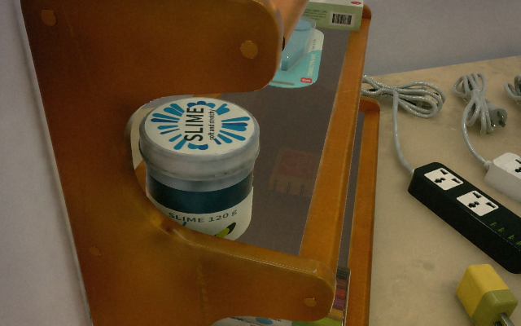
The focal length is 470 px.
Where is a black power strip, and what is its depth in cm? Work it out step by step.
Location: (427, 182)
Edge pixels: (458, 232), (487, 194)
Size in the image = √((487 − 458)² + (232 − 194)²) = 48 px
Physical size ≈ 5.8 cm
Depth = focal length × physical size / size in the image = 470 × 5.8 / 48 = 56.8 cm
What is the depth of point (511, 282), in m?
0.480
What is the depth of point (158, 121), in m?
0.253
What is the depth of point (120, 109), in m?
0.207
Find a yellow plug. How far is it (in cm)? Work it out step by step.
Location: (479, 294)
Edge pixels: (468, 313), (506, 284)
Size in the image = √((506 − 468)² + (313 − 284)²) = 48 px
Physical size ≈ 4.4 cm
Depth = focal length × physical size / size in the image = 470 × 4.4 / 48 = 43.1 cm
